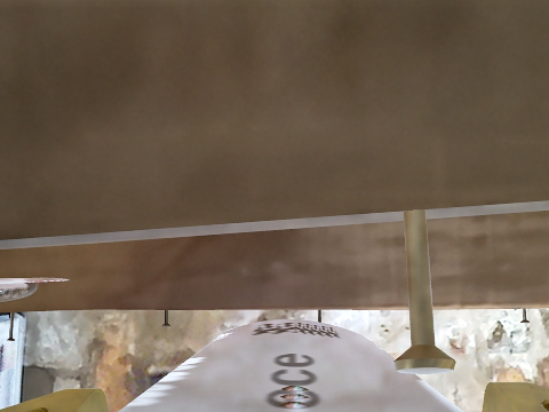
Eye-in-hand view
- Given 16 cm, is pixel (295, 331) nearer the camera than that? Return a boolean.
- False
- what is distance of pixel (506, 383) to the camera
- 9.0 cm
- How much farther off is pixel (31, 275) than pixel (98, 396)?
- 36.5 cm
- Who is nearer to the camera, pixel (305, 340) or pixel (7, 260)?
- Pixel (305, 340)
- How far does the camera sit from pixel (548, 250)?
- 44.4 cm
